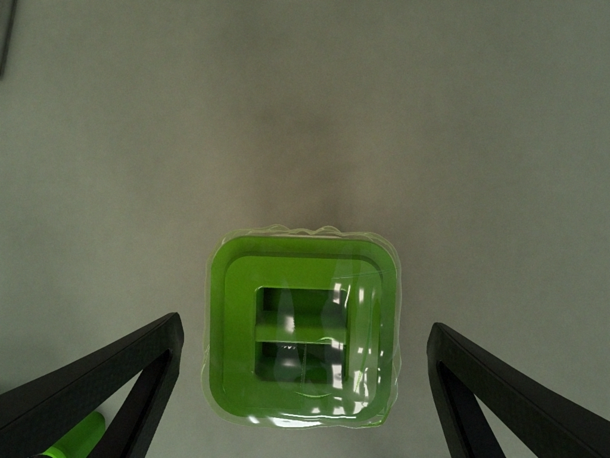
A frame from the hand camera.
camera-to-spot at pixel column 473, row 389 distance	66 mm
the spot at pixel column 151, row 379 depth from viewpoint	80 mm
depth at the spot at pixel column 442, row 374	84 mm
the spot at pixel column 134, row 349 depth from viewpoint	68 mm
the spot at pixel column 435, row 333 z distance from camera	88 mm
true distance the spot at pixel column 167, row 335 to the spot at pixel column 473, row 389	92 mm
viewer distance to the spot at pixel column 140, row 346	70 mm
